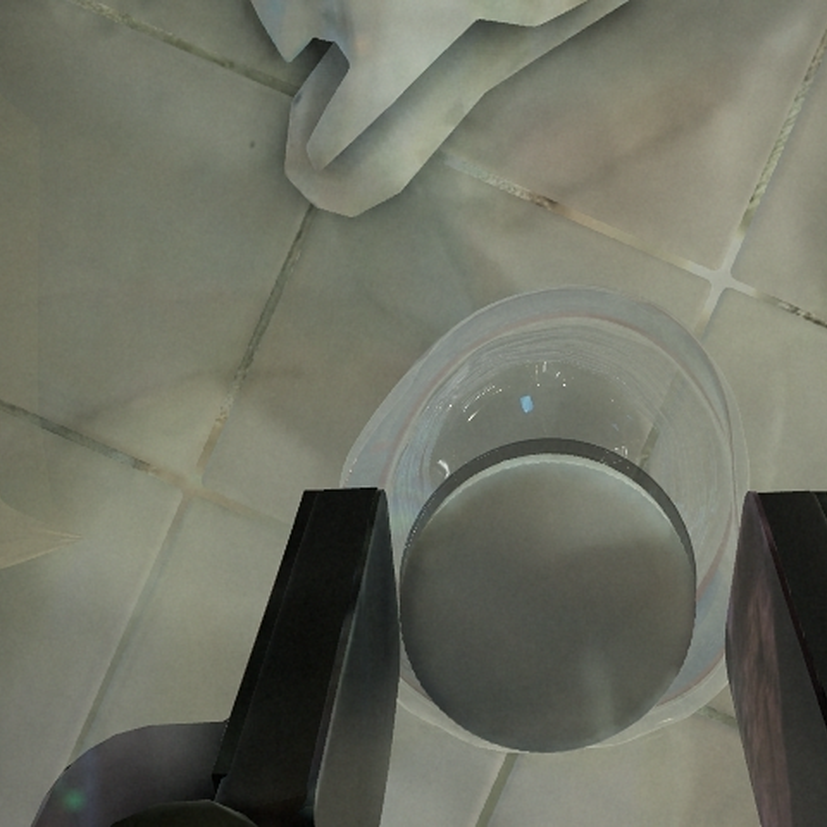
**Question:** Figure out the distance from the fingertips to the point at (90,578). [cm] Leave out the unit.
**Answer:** 23.2

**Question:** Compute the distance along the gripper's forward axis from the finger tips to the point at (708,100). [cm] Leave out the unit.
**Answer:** 21.7

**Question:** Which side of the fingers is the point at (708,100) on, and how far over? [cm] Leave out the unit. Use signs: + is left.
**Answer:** -4.5

